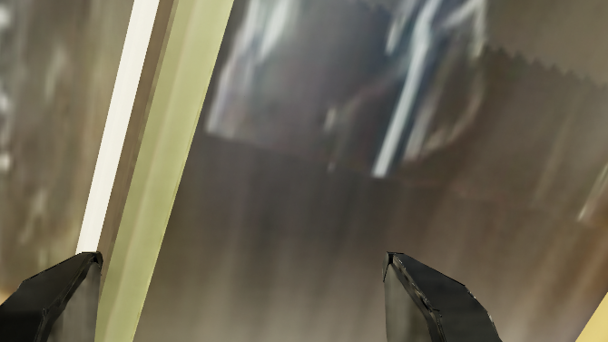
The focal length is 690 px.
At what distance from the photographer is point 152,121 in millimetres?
132

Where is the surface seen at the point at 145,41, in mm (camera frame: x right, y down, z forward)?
(-35, -29, 151)

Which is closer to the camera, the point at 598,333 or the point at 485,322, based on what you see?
the point at 485,322

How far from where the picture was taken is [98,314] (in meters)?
0.150

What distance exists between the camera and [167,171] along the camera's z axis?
13.8cm

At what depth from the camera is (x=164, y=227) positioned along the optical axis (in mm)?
144

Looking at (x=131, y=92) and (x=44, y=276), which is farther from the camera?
(x=131, y=92)

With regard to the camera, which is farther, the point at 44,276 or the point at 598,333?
the point at 598,333

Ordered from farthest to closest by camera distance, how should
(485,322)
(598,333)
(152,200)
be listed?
(598,333) > (152,200) > (485,322)

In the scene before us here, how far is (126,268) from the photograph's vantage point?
0.480 ft

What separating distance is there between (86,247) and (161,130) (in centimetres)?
5.4

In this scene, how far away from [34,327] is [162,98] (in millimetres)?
57

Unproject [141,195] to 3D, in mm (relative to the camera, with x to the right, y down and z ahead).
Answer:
(-34, 5, 139)

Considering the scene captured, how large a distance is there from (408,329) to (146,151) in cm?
6.3

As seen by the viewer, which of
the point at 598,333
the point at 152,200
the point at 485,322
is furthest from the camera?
the point at 598,333

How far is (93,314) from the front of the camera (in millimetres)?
112

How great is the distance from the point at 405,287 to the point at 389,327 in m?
0.013

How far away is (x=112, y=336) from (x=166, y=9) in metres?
0.074

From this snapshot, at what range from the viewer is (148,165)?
5.37 inches

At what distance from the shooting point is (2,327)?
85 millimetres

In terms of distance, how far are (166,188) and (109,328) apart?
1.50 inches

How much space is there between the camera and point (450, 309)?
93 mm

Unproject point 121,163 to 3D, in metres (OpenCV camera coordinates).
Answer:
(-0.042, -0.002, 0.156)
